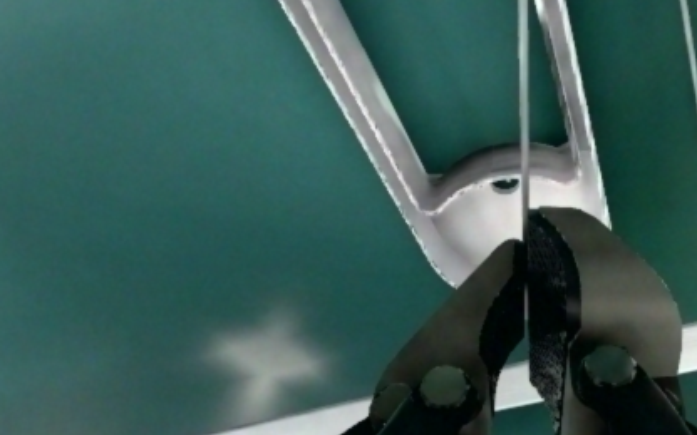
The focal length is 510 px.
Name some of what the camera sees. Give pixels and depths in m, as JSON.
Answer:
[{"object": "rod", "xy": [521, 2], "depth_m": 0.081}]

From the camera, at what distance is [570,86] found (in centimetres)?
12.8

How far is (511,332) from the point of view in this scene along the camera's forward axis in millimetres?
108

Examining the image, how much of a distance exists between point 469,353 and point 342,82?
8.2 cm

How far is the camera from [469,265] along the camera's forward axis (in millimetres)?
187

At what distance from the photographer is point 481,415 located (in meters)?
0.08

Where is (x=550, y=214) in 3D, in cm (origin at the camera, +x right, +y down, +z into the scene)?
(3.9, 0.0, 8.9)

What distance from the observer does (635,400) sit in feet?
0.20

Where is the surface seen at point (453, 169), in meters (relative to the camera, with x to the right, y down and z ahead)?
(0.036, -0.015, 0.162)

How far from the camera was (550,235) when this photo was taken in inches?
3.36

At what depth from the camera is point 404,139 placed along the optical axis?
15.9 cm

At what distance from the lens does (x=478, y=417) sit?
0.266 ft
